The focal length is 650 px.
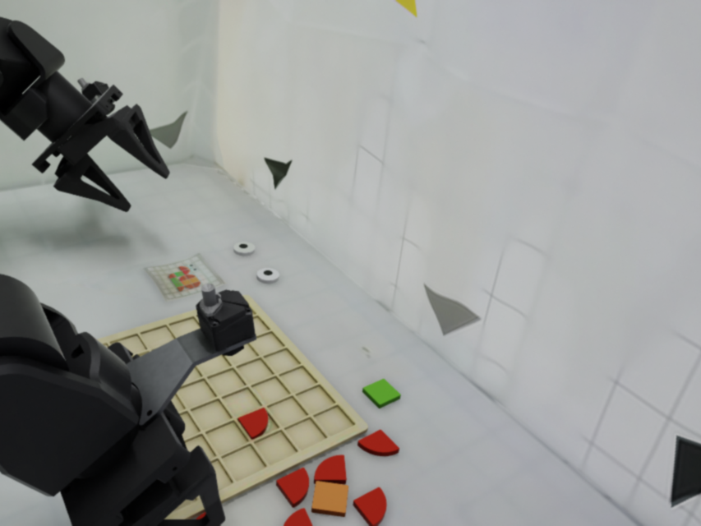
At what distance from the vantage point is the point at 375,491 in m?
0.48

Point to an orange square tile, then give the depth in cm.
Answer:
(335, 496), 47.7 cm

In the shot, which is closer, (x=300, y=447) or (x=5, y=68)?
(x=300, y=447)

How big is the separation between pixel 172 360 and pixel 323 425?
20.4 cm

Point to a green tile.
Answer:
[385, 396]

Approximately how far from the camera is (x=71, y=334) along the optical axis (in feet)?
1.12

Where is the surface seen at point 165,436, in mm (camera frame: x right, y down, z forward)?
(-97, 91, 339)

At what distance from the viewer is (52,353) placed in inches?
11.40

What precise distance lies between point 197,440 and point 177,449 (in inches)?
7.31

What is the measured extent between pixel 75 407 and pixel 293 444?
243 mm

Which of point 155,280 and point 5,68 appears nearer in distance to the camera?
point 5,68

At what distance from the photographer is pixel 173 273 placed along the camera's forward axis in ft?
2.32

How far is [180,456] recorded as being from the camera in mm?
335

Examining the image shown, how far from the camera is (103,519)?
0.32 meters

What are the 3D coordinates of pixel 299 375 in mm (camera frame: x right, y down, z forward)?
(-46, 101, 587)

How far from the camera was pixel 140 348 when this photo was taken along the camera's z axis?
59.6 cm

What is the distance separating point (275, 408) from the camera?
1.802 feet

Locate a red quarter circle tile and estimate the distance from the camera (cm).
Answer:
(328,469), 49.7 cm

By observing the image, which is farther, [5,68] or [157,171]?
[157,171]

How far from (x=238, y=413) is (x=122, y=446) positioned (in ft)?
0.67

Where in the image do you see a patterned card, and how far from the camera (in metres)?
(182, 274), 0.706 metres
